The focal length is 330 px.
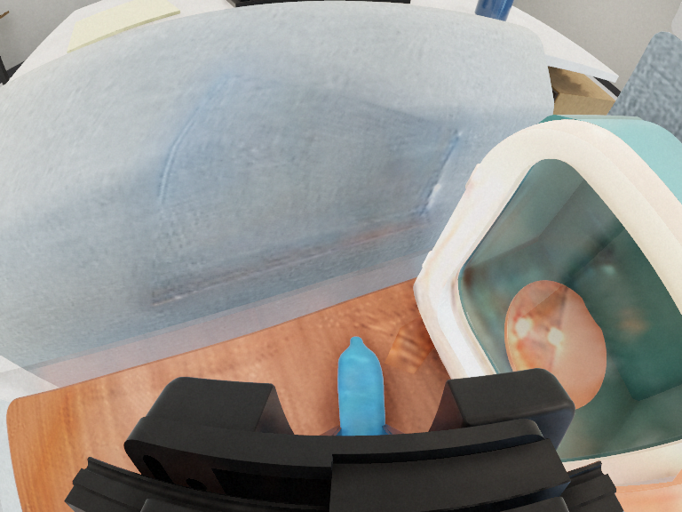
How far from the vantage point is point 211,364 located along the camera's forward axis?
16.7cm

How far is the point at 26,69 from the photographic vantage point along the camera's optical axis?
32.2cm

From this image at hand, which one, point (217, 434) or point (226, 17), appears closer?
point (217, 434)

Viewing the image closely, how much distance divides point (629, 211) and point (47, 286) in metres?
0.324

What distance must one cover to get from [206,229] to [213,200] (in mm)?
26

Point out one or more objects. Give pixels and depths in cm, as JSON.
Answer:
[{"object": "blue handled fork", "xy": [366, 370], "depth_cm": 15.2}]

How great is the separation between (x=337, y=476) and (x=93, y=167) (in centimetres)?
20.6

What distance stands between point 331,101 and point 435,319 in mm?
149

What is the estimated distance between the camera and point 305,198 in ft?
0.787

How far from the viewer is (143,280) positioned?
228 millimetres

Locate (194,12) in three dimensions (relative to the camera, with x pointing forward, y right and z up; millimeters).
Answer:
(416, -252, 416)

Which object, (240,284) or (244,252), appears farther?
(240,284)

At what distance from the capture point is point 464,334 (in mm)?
149

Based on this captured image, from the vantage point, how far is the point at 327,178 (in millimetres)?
234

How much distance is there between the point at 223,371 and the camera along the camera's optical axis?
166 millimetres

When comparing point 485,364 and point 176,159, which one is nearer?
point 485,364

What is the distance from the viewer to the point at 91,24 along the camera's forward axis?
408mm

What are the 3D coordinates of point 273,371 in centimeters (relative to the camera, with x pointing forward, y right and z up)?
(17.0, -3.7, -6.3)
